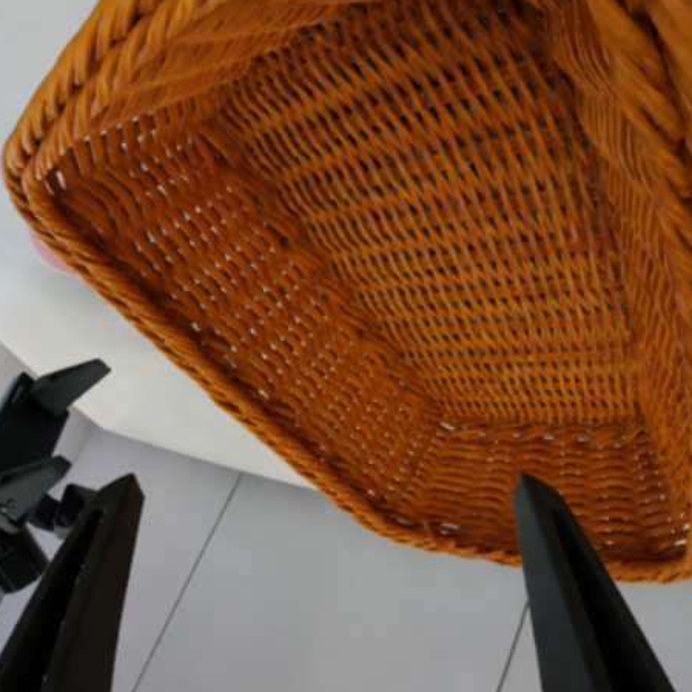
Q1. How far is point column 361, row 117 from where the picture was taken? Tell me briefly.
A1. Close to 157 mm.

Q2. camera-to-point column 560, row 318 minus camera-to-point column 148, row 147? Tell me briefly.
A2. 34 mm behind.

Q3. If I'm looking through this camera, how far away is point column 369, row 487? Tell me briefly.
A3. Approximately 275 mm.

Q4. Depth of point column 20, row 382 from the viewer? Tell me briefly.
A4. It's about 316 mm away.

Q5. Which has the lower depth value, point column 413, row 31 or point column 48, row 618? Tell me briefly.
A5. I'd say point column 48, row 618.

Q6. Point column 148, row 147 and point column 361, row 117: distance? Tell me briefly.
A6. roughly 76 mm

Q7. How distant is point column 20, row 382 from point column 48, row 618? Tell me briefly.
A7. That's roughly 302 mm.

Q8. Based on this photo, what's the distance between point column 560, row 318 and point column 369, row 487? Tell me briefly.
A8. Approximately 139 mm.

